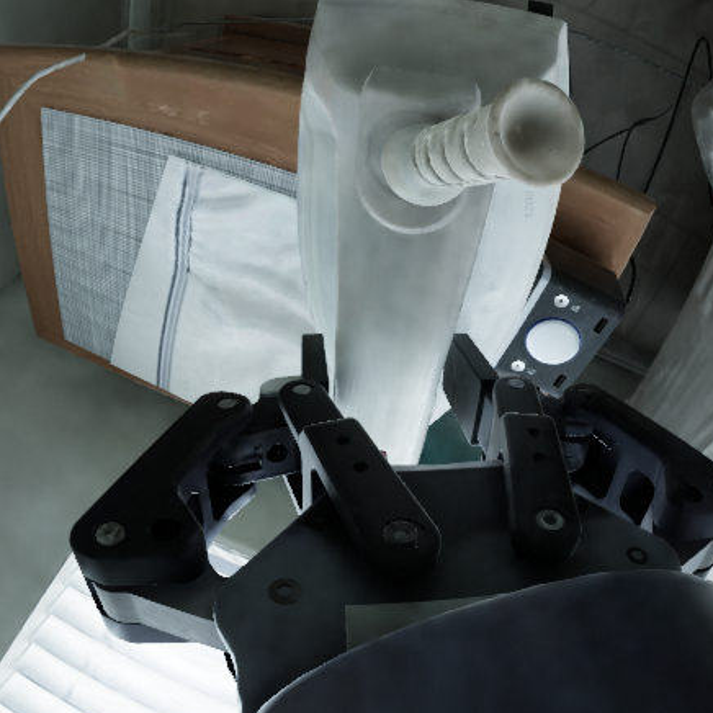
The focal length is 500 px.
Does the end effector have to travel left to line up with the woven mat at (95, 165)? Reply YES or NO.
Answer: YES
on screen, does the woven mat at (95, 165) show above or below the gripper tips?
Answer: above
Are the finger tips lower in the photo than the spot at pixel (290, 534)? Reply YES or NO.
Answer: NO
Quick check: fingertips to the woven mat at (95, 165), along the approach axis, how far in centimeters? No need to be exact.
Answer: 33 cm
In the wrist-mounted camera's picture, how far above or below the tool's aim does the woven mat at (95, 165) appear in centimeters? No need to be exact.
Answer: 6 cm up
